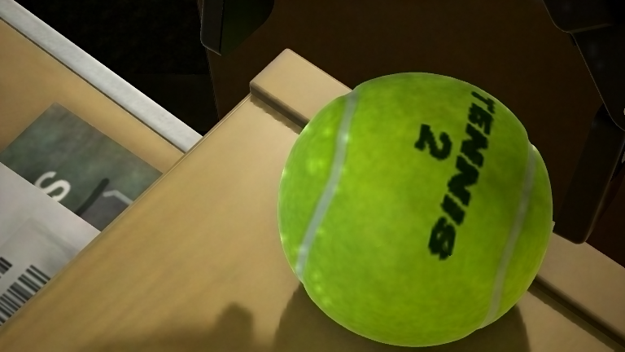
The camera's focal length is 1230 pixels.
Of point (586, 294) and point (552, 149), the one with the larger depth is point (552, 149).
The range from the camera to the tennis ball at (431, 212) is 269 mm.
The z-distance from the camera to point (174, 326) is 324 mm.
